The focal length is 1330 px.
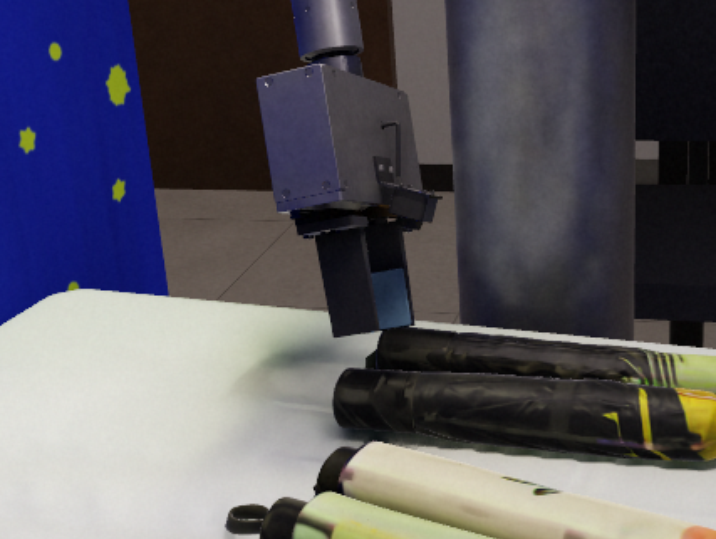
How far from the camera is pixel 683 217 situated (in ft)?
6.797

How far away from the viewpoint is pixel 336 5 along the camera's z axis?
33.50 inches

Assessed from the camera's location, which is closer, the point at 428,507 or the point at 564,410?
the point at 428,507

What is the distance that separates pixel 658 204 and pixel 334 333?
1.411 metres

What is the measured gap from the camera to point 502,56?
1.041 meters

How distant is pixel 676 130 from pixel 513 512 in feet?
5.125

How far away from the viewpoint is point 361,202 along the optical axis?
0.814m

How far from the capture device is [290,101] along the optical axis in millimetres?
797

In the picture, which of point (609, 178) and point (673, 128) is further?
point (673, 128)

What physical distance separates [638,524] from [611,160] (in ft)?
1.491

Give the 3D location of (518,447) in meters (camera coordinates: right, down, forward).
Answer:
(0.107, 0.119, 0.878)

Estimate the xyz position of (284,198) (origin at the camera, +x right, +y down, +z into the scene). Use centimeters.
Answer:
(-4.4, -4.2, 79.9)

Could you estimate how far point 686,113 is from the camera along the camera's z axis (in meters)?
2.158

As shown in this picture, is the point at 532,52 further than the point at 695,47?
No

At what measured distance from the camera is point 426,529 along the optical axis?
0.702m

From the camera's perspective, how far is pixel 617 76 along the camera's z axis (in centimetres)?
105.9

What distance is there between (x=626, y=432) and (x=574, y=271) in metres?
0.274
